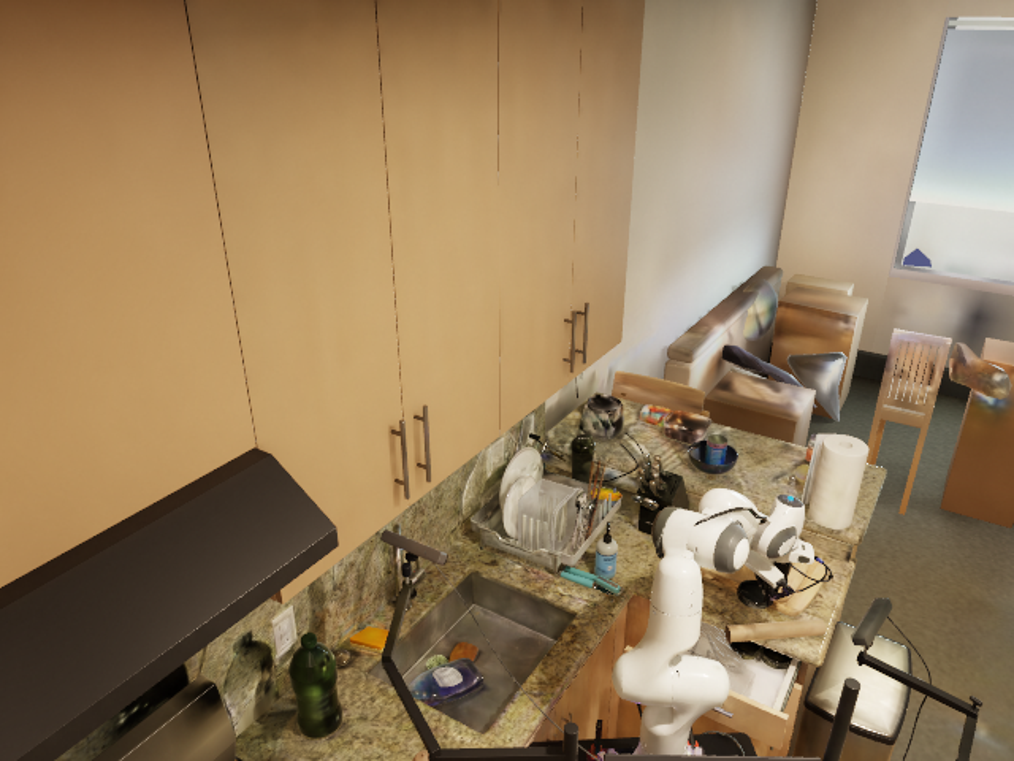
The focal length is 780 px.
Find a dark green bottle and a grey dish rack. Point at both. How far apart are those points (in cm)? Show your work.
Dark green bottle: pixel (304, 680), depth ≈ 185.8 cm
Grey dish rack: pixel (484, 519), depth ≈ 268.4 cm
Gap across the image ≈ 46.9 cm
Depth gap = 268.4 − 185.8 = 82.6 cm
Straight-line distance = √(gap across the image² + depth gap²) = √(46.9² + 82.6²) = 95.0 cm
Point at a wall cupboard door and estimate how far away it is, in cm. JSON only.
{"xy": [601, 40], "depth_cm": 208.9}
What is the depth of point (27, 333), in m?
0.990
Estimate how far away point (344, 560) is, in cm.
215.7
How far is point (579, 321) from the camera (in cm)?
238.4
